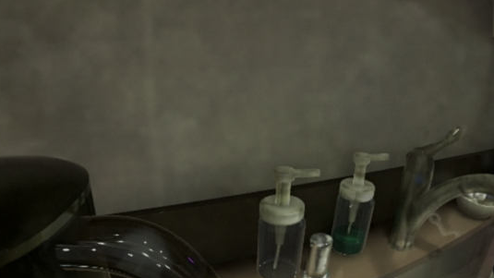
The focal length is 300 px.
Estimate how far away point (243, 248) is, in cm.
45.4
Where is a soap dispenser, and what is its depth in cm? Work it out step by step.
Pixel: (272, 228)
Endpoints: (259, 218), (305, 227)
Size in pixels = √((305 − 259)² + (227 − 218)²) = 47 px
Physical size ≈ 6.2 cm
Distance = focal length × physical size / size in pixels = 300 × 6.2 / 47 = 39.6 cm
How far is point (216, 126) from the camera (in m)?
0.386
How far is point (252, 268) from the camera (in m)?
0.437
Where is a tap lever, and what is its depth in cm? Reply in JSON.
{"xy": [455, 131], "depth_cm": 33.7}
